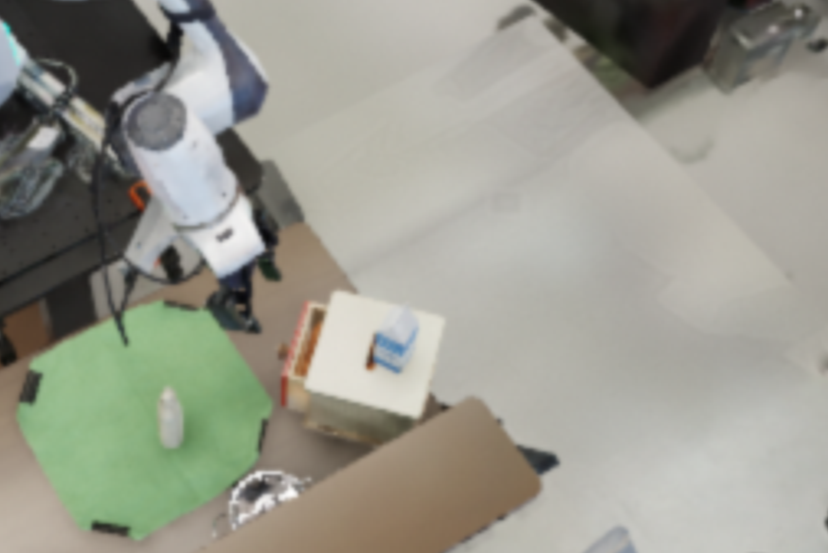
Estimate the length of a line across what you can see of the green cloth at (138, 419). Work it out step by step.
True size ≈ 29.5 cm
Endpoints: (46, 473), (243, 360)
Size in pixels = sqrt((243 - 46)^2 + (473 - 360)^2) = 227 px
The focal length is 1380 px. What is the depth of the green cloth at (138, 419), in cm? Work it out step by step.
Depth = focal length * true size / size in pixels = 1380 * 29.5 / 227 = 179.3 cm
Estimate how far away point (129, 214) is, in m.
1.940
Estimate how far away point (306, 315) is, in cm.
177.7
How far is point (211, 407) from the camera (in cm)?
180.8
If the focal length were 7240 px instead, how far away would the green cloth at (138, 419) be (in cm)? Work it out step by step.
Depth = focal length * true size / size in pixels = 7240 * 29.5 / 227 = 940.9 cm
